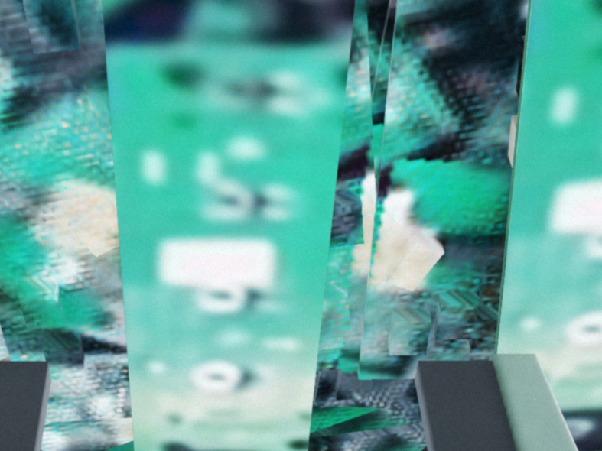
### What's the remaining forward stroke to the green circuit board at (238, 89)?
2.5 cm.

### I'd like the distance from the camera to pixel (112, 316).
14.9 cm.

### Straight-line distance, gripper fingertips to pixel (584, 261)?
5.1 cm.

### How much lateral travel brings the tool tip in line with pixel (112, 316)?
Left 1.6 cm.

